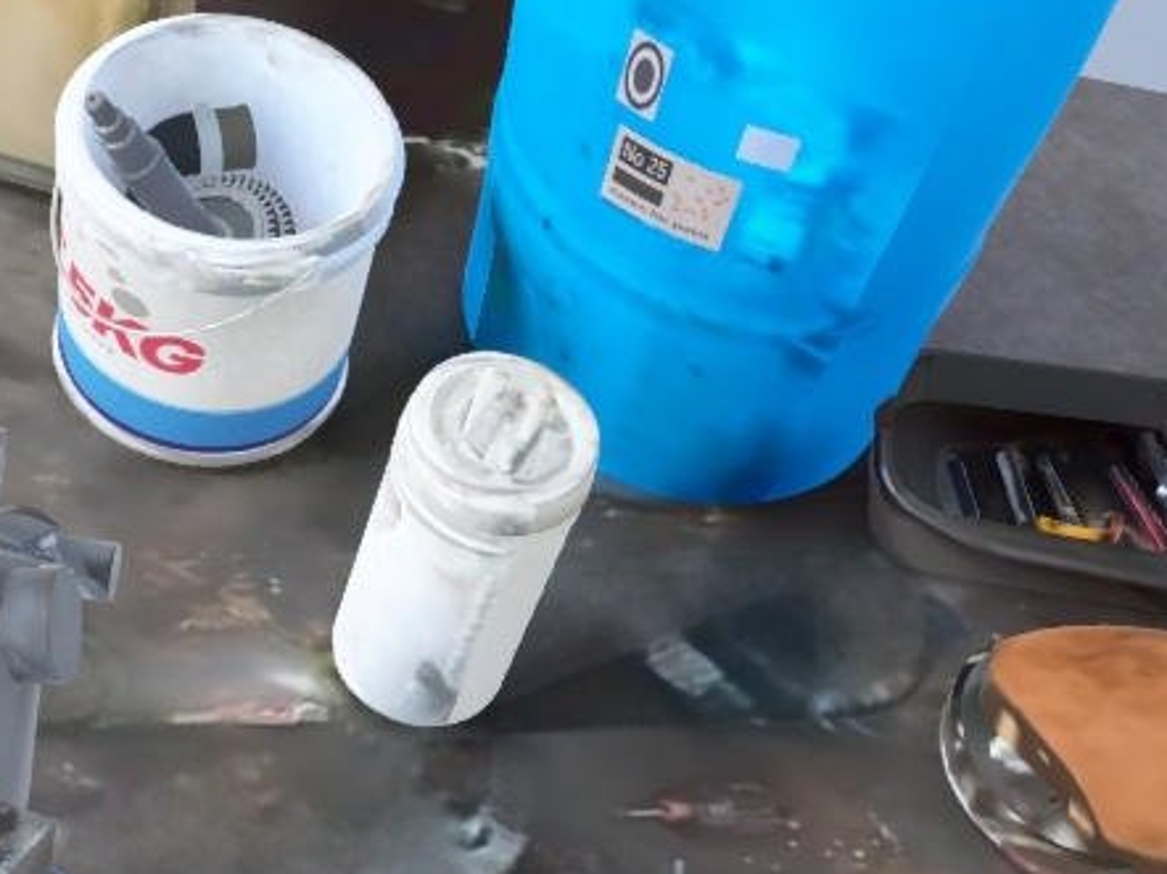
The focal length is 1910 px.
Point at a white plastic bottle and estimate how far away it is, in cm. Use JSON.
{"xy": [479, 466], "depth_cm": 90.2}
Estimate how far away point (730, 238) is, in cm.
100.2
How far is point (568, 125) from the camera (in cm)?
102.1
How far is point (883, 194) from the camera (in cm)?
96.8
